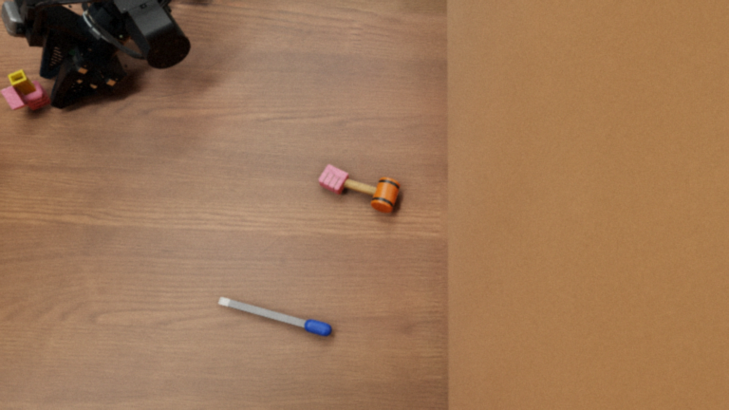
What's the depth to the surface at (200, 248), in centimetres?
64.4 cm

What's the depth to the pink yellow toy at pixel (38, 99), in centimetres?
68.5 cm

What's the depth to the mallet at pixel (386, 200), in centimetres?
65.0 cm

